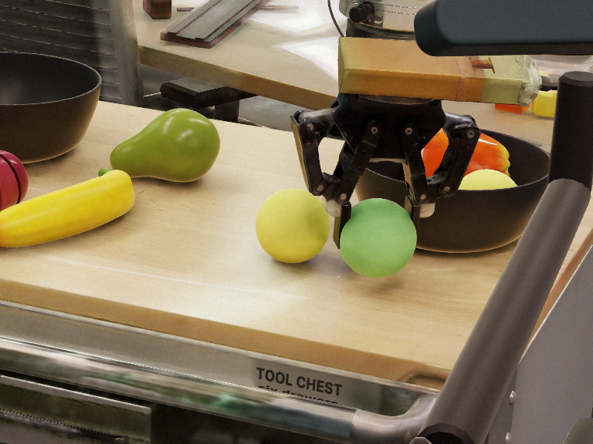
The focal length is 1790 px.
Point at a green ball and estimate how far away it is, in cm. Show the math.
Pixel: (378, 222)
Endpoints: (364, 275), (394, 202)
Apparent span = sqrt((394 - 364)^2 + (275 - 202)^2) = 79 px
Actual span: about 6.0 cm
Depth = focal length * actual span / apparent span = 1790 * 6.0 / 79 = 135.9 cm
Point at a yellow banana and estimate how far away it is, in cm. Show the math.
Pixel: (73, 203)
Endpoints: (56, 191), (74, 234)
Apparent span = sqrt((74 - 56)^2 + (234 - 191)^2) = 47 px
Actual span: about 3.9 cm
Depth = focal length * actual span / apparent span = 1790 * 3.9 / 47 = 148.5 cm
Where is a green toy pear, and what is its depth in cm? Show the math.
Pixel: (191, 136)
Endpoints: (117, 145), (220, 145)
Apparent span = 220 - 117 = 103 px
Actual span: about 9.1 cm
Depth = focal length * actual span / apparent span = 1790 * 9.1 / 103 = 158.1 cm
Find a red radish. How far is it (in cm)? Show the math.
Pixel: (18, 173)
Endpoints: (9, 152), (24, 197)
Apparent span = sqrt((24 - 9)^2 + (197 - 152)^2) = 47 px
Actual span: about 3.9 cm
Depth = focal length * actual span / apparent span = 1790 * 3.9 / 47 = 148.5 cm
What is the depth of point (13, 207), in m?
1.41
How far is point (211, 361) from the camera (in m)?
1.31
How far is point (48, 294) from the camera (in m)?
1.35
